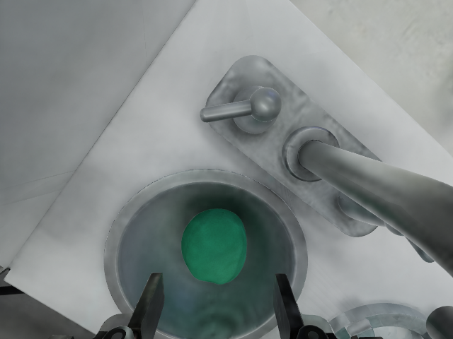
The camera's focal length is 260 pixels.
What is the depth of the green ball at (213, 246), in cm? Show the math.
True size ≈ 6.4 cm
Opposite edges: (213, 209), (213, 283)
Apparent size = 283 - 209 = 74 px
Depth = focal length × true size / apparent size = 260 × 6.4 / 74 = 22.5 cm
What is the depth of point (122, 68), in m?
0.146
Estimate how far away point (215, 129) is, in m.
0.176
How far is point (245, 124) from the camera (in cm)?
15.5
